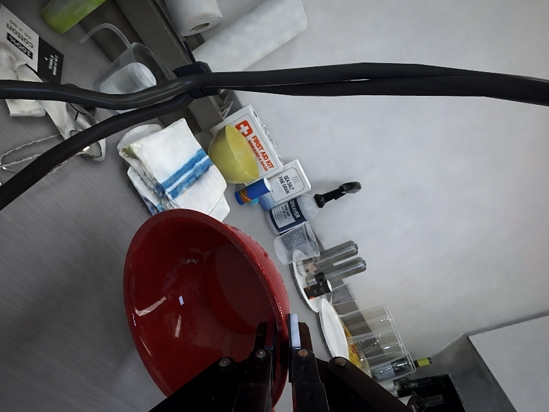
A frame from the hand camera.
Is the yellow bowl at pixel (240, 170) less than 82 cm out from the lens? yes
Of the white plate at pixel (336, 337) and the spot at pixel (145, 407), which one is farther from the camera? the white plate at pixel (336, 337)
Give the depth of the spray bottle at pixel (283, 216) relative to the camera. approximately 79.7 cm
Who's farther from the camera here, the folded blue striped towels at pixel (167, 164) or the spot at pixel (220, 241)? the folded blue striped towels at pixel (167, 164)
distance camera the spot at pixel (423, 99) approximately 72.7 cm
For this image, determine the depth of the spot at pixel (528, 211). approximately 87.5 cm
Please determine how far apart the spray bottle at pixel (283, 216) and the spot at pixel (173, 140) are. approximately 45.1 cm
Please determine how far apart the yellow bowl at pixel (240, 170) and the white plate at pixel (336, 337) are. approximately 75.6 cm
